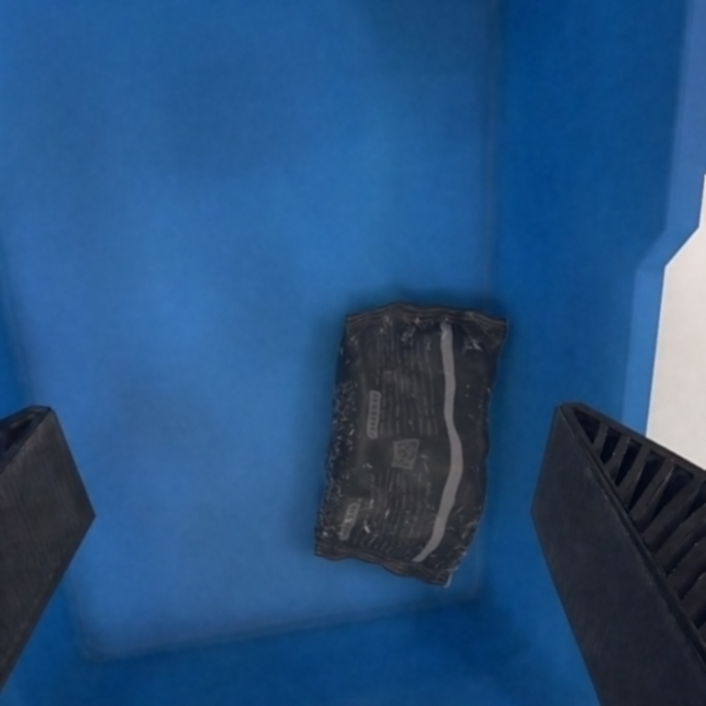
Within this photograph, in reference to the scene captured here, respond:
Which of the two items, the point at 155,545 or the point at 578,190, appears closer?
the point at 578,190

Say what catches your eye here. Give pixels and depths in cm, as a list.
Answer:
- black packet (435, 467): 20.9 cm

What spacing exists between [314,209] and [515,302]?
86 mm

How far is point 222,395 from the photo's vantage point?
21.4cm

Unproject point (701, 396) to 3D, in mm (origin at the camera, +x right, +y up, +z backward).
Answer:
(170, -21, -258)

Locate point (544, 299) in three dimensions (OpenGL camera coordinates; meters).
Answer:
(0.070, 0.020, -0.192)

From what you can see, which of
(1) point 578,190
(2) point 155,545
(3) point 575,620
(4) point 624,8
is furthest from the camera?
(2) point 155,545

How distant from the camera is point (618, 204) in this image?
0.520ft

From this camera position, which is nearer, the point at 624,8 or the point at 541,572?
the point at 624,8

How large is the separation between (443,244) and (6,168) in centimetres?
16.0

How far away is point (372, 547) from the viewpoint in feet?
0.738

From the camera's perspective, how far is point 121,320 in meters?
0.200

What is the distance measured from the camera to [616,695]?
0.067m

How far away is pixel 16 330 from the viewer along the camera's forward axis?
19.4cm

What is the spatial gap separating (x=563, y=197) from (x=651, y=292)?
0.042 m

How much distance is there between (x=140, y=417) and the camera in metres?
0.211

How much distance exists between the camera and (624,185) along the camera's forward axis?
155mm

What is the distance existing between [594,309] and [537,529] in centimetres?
10.2
